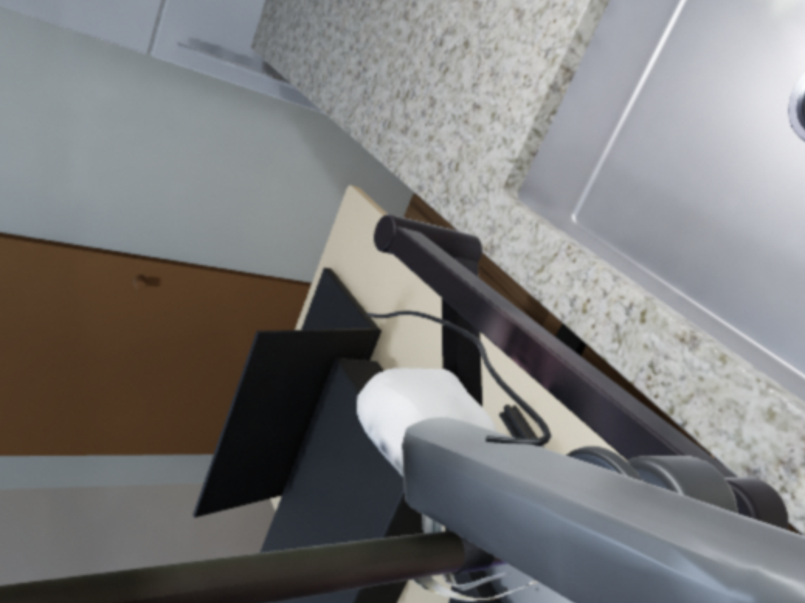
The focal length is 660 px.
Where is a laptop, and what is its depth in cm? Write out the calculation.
Pixel: (269, 427)
Edge pixels: (202, 515), (349, 291)
Apparent span = sqrt((349 - 202)^2 + (515 - 291)^2) = 268 px
Real span ≈ 46.6 cm
Depth = focal length * real span / apparent span = 660 * 46.6 / 268 = 114.8 cm
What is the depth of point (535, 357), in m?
0.358
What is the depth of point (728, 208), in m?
0.824
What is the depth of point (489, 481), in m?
0.223
